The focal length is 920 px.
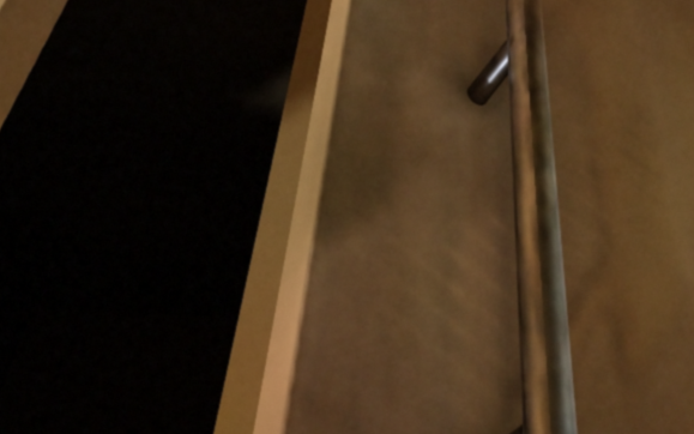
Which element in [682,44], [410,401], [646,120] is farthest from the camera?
[682,44]

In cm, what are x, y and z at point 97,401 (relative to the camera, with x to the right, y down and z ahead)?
(-26.3, 19.4, 96.5)

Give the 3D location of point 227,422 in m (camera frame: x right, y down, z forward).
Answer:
(-0.056, 0.096, 0.426)

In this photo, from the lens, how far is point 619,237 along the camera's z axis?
0.271 metres

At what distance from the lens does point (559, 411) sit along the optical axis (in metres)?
0.173

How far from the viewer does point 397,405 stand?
198mm

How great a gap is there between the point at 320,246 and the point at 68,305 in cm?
89.1

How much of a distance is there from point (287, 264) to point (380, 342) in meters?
0.034

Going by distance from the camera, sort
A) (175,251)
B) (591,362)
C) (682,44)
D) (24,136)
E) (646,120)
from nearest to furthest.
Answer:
(591,362)
(646,120)
(682,44)
(24,136)
(175,251)

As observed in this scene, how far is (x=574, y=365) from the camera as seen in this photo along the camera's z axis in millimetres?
230

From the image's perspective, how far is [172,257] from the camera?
965 millimetres

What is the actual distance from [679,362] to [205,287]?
787 millimetres

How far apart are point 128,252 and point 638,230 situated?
0.759 m

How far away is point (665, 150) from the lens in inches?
12.36

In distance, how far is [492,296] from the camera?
232 mm

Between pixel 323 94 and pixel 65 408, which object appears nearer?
pixel 323 94

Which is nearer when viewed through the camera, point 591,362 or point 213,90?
point 591,362

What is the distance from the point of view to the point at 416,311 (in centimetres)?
21.7

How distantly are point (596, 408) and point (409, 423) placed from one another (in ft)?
0.181

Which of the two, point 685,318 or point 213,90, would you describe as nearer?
point 685,318

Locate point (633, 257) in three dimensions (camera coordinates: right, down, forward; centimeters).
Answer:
(8.3, 1.2, 26.9)

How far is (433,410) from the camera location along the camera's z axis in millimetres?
201

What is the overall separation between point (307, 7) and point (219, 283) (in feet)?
1.359
